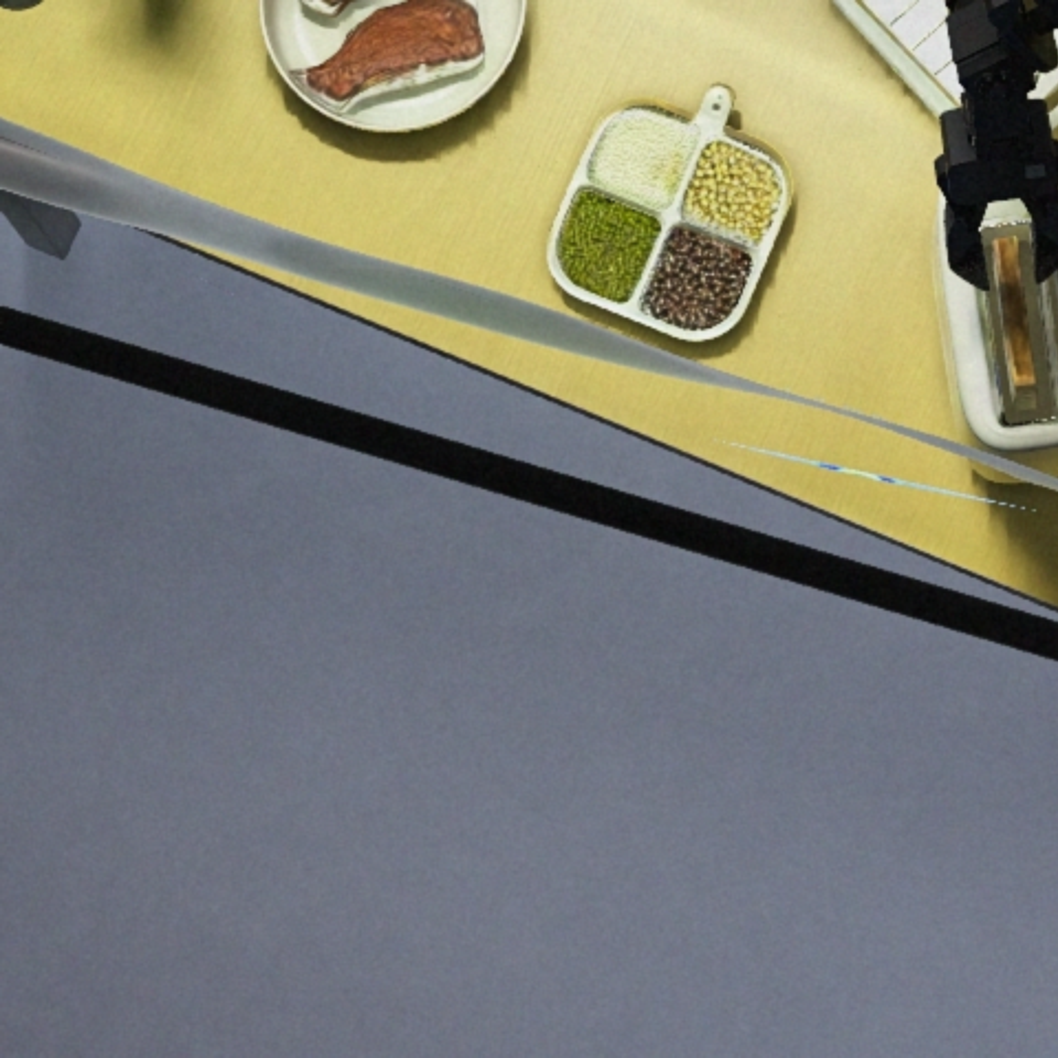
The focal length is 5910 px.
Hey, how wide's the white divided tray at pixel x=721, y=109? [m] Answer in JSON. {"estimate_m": 0.17}
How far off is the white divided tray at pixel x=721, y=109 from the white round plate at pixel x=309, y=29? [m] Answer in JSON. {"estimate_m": 0.33}
